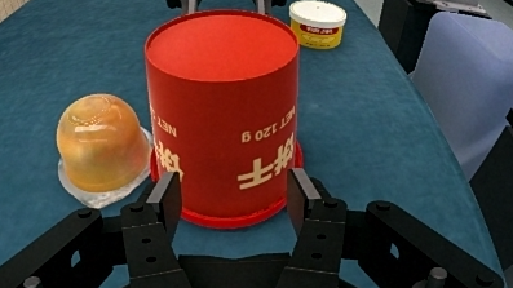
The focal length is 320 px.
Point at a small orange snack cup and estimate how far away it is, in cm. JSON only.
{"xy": [98, 144], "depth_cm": 21.5}
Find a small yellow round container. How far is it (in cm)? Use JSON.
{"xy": [309, 34], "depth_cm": 39.1}
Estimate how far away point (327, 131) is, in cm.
28.8
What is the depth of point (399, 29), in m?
0.614
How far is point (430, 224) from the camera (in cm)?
21.0
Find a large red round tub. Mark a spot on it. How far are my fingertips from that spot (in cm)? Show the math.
Where the fingertips would meet: at (233, 192), depth ~ 15.1 cm
Large red round tub: at (242, 167), depth ~ 18.7 cm
Ahead = object depth - fingertip depth = 18.7 - 15.1 = 3.6 cm
Right of the fingertips ~ 0.5 cm
Down from the fingertips ~ -0.7 cm
Distance = sqrt(ahead**2 + right**2 + down**2) = sqrt(3.6**2 + 0.5**2 + (-0.7)**2) = 3.7 cm
